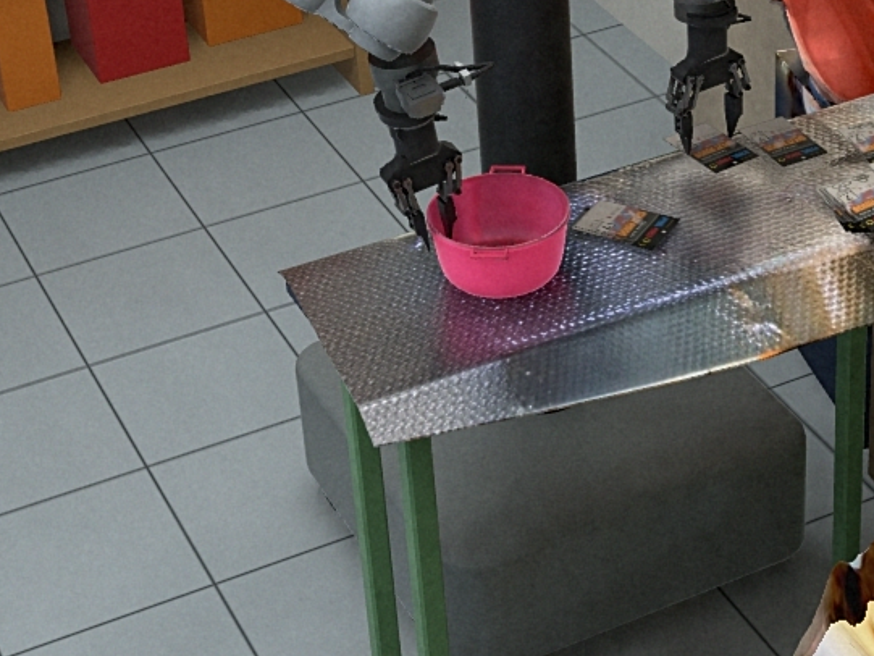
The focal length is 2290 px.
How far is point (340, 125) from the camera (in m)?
4.497
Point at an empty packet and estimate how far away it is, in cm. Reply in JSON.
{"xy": [713, 152], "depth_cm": 283.7}
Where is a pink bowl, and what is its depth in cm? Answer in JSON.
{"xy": [546, 212], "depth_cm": 271.0}
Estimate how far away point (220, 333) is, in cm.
388.6
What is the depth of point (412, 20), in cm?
242.4
